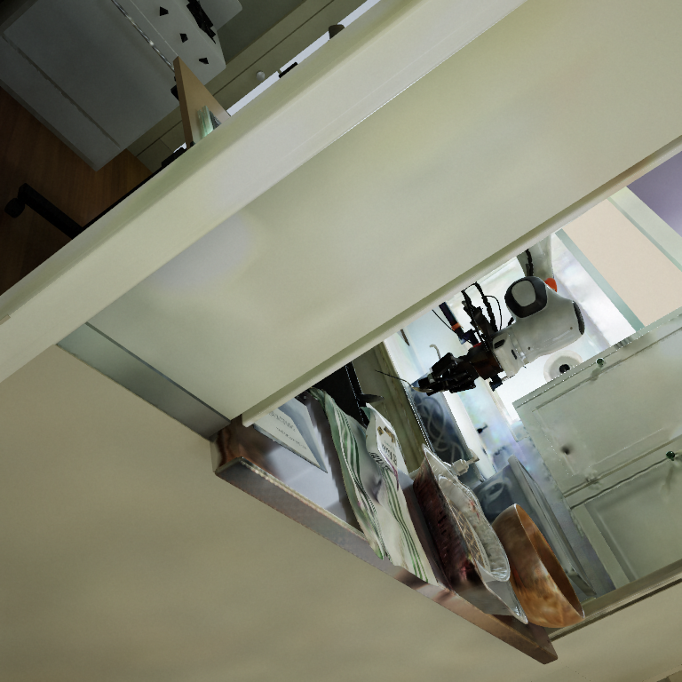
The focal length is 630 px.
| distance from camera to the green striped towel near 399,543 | 0.99 m |
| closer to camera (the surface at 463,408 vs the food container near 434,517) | the food container near 434,517 |
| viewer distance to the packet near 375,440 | 1.05 m |
